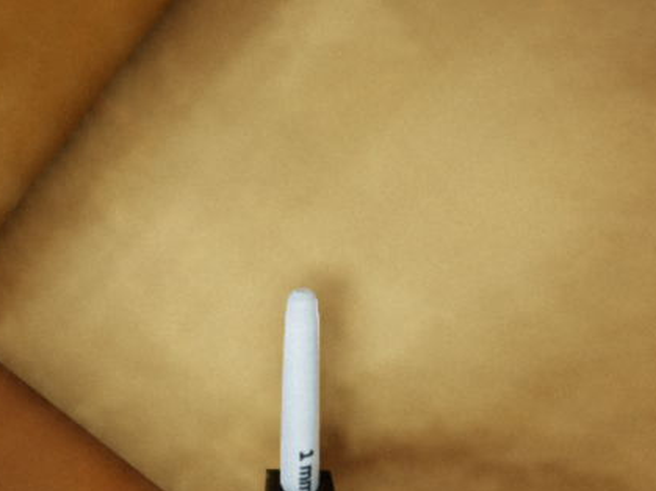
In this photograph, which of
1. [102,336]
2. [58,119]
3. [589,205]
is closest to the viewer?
[58,119]

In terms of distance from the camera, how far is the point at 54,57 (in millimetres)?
64

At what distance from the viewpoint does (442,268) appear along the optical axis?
116 millimetres

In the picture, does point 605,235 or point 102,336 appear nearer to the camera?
point 102,336

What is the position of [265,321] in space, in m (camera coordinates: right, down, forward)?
(-0.027, 0.030, 0.108)

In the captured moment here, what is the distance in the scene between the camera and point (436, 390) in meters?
0.124

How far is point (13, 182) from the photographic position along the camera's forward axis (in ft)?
0.256

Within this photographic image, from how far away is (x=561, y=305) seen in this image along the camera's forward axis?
125 mm

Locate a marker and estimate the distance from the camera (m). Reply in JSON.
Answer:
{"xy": [301, 302], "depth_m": 0.076}

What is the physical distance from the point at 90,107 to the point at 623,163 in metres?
0.182

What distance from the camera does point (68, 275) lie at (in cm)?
9.2

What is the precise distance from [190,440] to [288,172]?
11.6cm

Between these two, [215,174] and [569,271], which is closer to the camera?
[215,174]

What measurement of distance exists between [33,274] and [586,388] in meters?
0.218

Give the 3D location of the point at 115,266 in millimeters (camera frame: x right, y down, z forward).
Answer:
(-82, 8, 95)

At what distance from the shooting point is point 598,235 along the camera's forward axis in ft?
0.403

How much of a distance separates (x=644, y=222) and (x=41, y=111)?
201mm

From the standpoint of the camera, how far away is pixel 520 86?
110 mm
